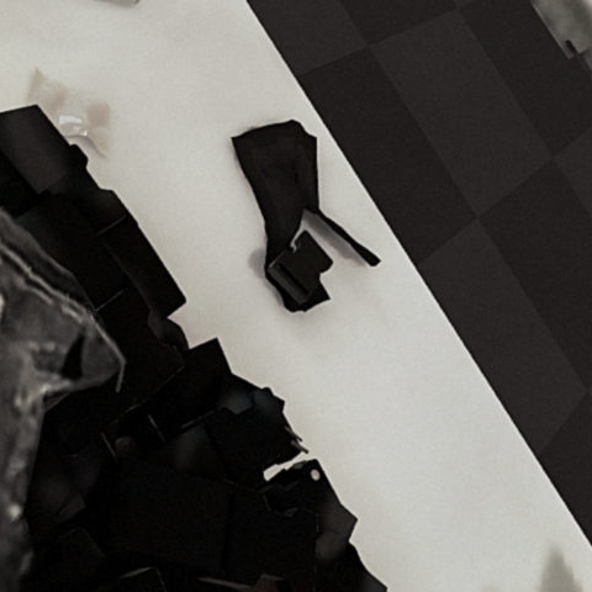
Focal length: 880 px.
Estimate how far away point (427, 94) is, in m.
2.25
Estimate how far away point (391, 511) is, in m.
0.60
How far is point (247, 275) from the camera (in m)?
0.60
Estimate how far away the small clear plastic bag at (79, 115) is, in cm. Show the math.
True size ~ 5.7 cm
Opposite edges: (29, 91), (108, 129)
Apparent size = sqrt((108 - 29)**2 + (129 - 91)**2) = 88 px
Distance from the camera = focal length * true size / apparent size = 880 * 5.7 / 88 = 57.0 cm
